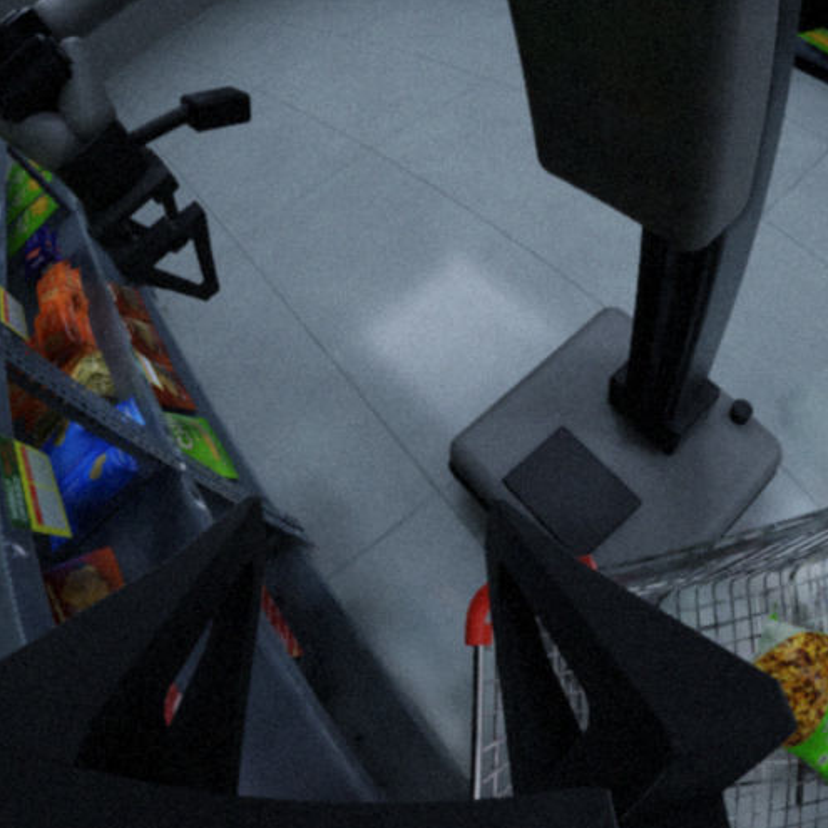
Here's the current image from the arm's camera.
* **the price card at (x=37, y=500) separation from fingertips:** 391 millimetres
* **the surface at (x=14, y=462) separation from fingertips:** 412 millimetres
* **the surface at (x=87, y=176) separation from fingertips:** 309 millimetres
